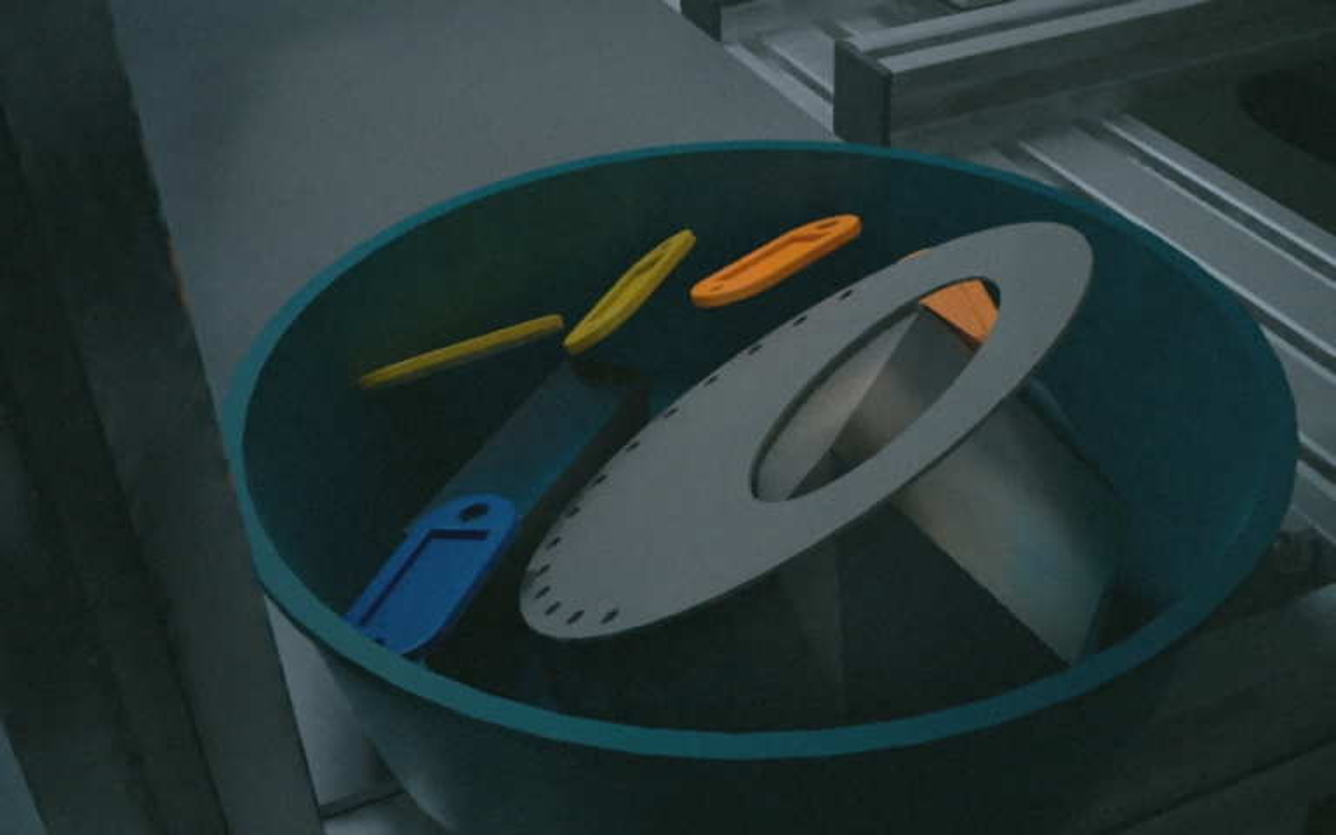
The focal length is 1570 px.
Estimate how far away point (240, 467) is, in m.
0.250
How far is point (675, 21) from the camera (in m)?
0.551
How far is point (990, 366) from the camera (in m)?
0.218
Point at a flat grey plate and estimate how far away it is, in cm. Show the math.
Pixel: (651, 571)
Endpoints: (525, 620), (1088, 245)
Size in pixels = sqrt((1088 - 525)^2 + (620 - 245)^2) = 676 px
Physical size ≈ 10.3 cm
Depth = focal length * physical size / size in pixels = 1570 * 10.3 / 676 = 23.9 cm
